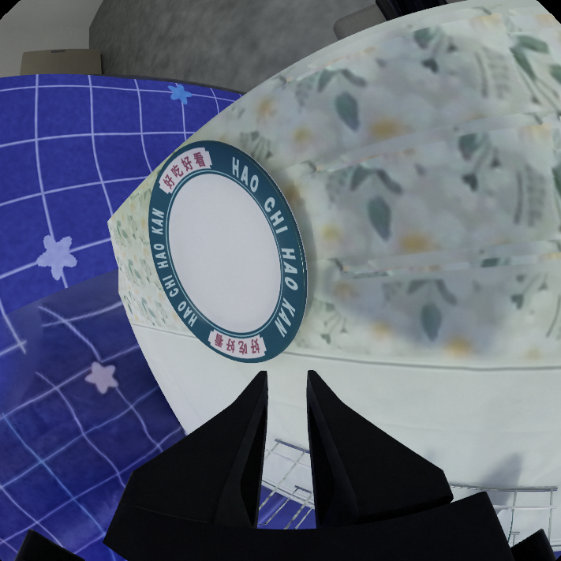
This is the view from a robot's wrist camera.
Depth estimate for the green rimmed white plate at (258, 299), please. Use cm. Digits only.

20.0

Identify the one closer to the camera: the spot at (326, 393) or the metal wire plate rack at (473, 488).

spot at (326, 393)

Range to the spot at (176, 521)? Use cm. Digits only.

2.8

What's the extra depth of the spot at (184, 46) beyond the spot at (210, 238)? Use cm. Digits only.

80.4

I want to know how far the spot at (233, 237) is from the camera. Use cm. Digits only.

19.4

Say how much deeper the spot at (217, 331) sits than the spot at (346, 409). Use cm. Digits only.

16.9

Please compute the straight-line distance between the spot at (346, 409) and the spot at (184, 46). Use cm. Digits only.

173.2

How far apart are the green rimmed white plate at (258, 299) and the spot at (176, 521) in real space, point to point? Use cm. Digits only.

17.4

